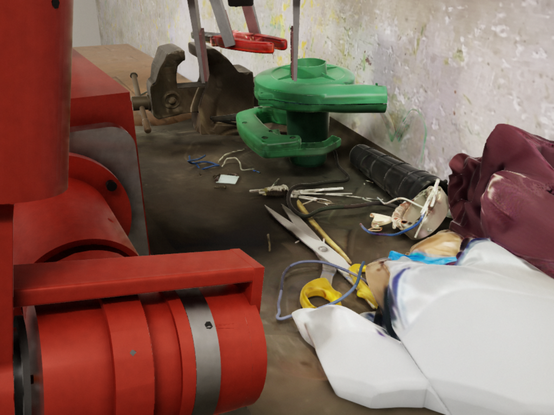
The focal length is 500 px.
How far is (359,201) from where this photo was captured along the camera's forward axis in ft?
2.55

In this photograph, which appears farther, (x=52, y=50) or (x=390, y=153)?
(x=390, y=153)

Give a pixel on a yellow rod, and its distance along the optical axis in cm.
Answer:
[318, 230], 68.5 cm

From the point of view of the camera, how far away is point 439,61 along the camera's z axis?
0.74m

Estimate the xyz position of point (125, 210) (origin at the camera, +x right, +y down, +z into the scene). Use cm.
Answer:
(-13.0, 0.3, 42.9)

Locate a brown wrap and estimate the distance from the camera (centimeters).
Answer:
[436,247], 53.8 centimeters

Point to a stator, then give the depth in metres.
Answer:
[431,214], 0.621 metres

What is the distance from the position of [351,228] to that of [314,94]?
0.719 ft

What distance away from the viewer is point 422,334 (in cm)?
42.8

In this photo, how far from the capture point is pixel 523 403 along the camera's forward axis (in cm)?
37.7

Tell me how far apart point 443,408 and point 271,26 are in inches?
37.91

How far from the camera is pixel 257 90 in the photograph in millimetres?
826

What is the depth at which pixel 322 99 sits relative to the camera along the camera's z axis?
76.8 cm

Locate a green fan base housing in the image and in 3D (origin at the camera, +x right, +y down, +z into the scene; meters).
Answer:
[314, 129], at (0.064, -0.134, 0.859)

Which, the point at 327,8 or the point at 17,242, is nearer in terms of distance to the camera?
the point at 17,242

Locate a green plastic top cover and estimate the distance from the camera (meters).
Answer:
(320, 78), 0.819 meters

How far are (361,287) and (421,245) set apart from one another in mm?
81

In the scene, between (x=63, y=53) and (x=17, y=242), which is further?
(x=17, y=242)

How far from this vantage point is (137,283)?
24.2 centimetres

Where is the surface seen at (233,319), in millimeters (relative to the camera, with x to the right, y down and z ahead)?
(-23, 60, 269)

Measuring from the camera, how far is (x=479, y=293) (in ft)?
1.40

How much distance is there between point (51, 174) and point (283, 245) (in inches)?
18.53
